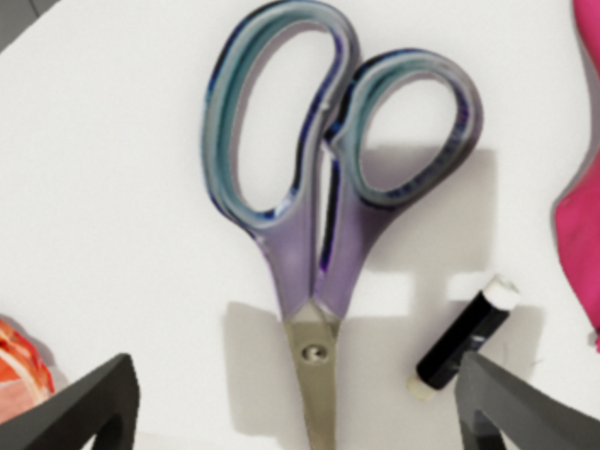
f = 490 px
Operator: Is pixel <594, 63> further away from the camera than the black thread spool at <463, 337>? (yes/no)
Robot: No
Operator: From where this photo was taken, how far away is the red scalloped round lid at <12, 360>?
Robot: 183 mm
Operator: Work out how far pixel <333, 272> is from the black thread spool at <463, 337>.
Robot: 58 mm
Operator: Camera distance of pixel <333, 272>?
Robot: 168 mm
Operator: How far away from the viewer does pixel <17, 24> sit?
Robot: 805 mm
